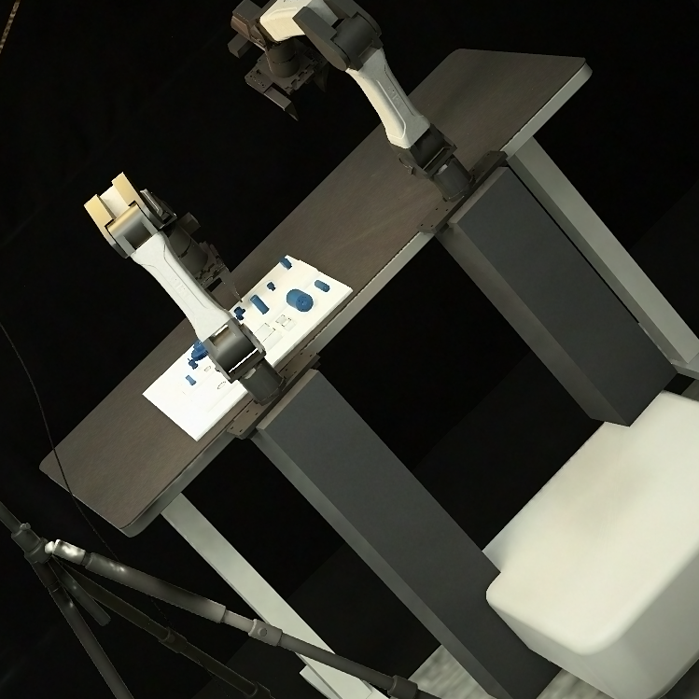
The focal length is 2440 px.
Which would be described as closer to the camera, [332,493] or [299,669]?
[332,493]

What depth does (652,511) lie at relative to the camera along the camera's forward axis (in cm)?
415.2

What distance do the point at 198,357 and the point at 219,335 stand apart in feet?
1.319

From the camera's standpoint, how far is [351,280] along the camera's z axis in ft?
14.339

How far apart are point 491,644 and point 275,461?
512 mm

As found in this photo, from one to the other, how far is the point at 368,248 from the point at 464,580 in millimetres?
626

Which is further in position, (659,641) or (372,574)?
(372,574)

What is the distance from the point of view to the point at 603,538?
4.197m

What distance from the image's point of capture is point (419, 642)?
4.836 meters

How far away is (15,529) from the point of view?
4135 mm

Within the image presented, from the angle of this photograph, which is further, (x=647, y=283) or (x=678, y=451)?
(x=647, y=283)

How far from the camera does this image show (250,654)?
208.45 inches

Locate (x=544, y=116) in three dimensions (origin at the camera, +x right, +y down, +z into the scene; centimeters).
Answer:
(35.1, -42.0, 438.7)

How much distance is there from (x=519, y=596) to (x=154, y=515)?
64.9 centimetres

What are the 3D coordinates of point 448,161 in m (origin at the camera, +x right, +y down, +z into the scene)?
(0.174, -0.329, 4.282)

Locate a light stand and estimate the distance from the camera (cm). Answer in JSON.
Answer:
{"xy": [399, 687], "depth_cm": 425.9}

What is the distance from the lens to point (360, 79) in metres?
4.173

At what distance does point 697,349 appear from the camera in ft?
16.040
